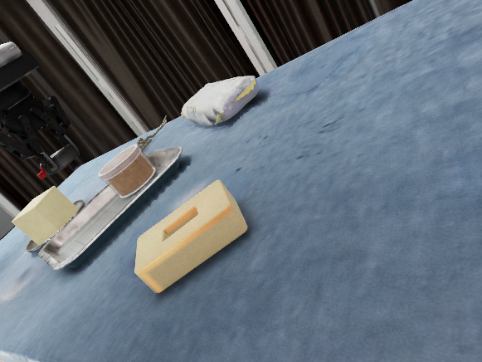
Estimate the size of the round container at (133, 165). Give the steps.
Physical span ≈ 7.6 cm
Edges: (110, 186), (146, 156)
Span in pixels = √((146 − 110)² + (186 − 156)²) = 47 px
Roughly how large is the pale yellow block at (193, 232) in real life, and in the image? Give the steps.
Physical span ≈ 10.7 cm
Edges: (136, 273), (236, 202)
Span in pixels = √((236 − 136)² + (273 − 202)²) = 123 px
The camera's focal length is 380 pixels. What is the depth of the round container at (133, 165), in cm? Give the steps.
Distance from the camera = focal length × physical span / span in pixels = 380 × 7.6 / 47 = 61.4 cm
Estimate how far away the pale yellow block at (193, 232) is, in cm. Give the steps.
Distance from the camera = focal length × physical span / span in pixels = 380 × 10.7 / 123 = 33.1 cm
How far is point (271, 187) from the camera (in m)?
0.367
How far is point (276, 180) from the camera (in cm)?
37.1
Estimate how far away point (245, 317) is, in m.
0.251
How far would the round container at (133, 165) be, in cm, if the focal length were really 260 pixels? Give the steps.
Distance from the camera = focal length × physical span / span in pixels = 260 × 7.6 / 47 = 42.0 cm
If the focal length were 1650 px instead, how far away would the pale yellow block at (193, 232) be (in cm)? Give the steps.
Distance from the camera = focal length × physical span / span in pixels = 1650 × 10.7 / 123 = 143.5 cm
